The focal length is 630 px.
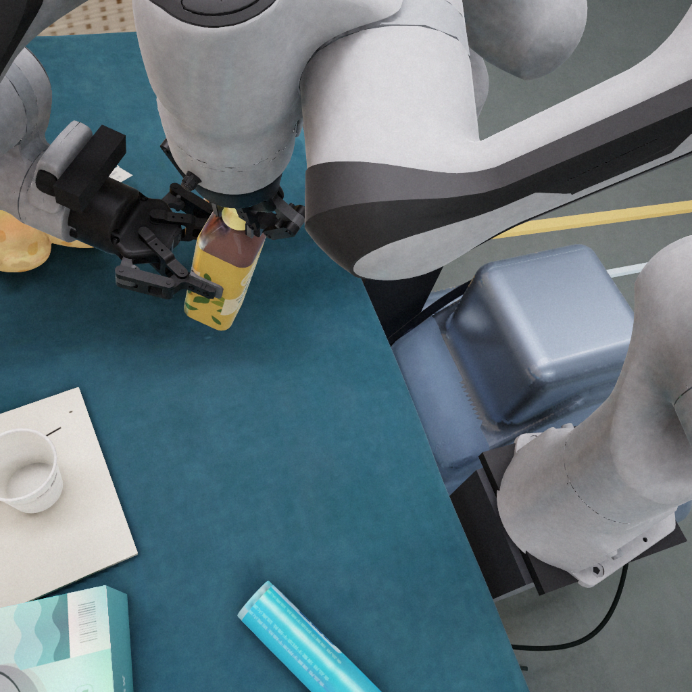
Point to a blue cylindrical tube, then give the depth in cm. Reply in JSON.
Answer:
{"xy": [294, 647], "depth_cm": 60.4}

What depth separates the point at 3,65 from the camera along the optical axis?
1.540ft

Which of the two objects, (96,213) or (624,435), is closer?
(624,435)

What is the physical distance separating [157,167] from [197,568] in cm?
57.6

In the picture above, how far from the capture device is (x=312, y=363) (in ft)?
2.662

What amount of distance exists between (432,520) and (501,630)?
0.444ft

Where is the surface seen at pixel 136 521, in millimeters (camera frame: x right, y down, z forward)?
(-225, 188, 679)

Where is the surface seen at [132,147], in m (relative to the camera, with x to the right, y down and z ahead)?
(-0.318, -0.295, 0.942)

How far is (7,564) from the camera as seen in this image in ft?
2.069

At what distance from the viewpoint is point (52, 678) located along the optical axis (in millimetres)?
529

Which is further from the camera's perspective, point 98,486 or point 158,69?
point 98,486

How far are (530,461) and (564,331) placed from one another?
231 mm

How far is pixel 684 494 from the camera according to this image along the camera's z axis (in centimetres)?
54.9

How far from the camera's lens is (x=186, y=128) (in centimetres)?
36.6

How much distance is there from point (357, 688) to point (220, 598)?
16.4cm

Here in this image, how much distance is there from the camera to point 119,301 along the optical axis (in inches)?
31.88

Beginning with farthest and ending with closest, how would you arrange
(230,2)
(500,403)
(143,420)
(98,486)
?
(500,403) → (143,420) → (98,486) → (230,2)

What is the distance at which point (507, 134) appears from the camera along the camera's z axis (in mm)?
292
